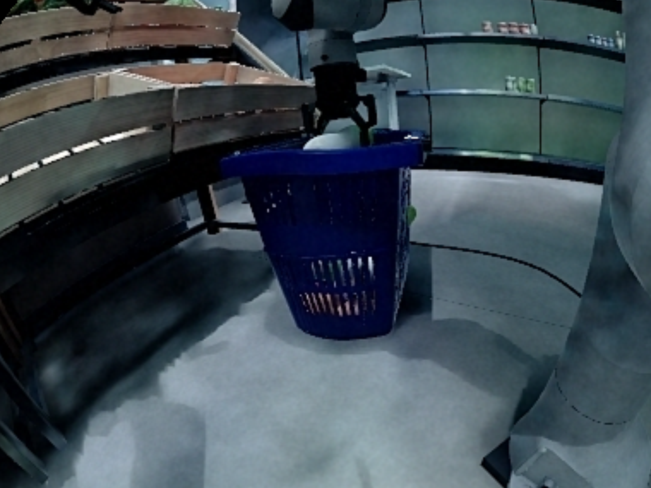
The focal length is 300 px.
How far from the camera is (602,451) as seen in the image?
140 mm

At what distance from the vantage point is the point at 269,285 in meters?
0.804

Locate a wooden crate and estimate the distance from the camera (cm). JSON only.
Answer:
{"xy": [117, 33], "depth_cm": 51.8}

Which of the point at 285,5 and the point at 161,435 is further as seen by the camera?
the point at 161,435

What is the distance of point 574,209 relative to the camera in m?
1.031

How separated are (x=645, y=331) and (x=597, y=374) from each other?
0.171ft

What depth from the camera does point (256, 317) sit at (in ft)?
2.197

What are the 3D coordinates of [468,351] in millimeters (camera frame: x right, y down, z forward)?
(247, 186, 460)

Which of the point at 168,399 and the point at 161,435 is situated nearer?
the point at 161,435

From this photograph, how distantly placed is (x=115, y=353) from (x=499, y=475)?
0.821 m

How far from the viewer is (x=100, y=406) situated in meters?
0.440

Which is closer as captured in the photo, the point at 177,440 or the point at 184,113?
the point at 177,440

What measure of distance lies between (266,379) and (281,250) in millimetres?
226

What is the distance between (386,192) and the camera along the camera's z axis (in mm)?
400

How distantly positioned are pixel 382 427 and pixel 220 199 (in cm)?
175.1

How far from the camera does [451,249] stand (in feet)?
2.735

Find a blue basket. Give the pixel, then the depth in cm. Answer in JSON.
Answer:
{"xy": [370, 223], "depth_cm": 41.9}

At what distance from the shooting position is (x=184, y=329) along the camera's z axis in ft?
2.178

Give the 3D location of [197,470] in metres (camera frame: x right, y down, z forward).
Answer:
(-0.196, 0.314, 0.323)
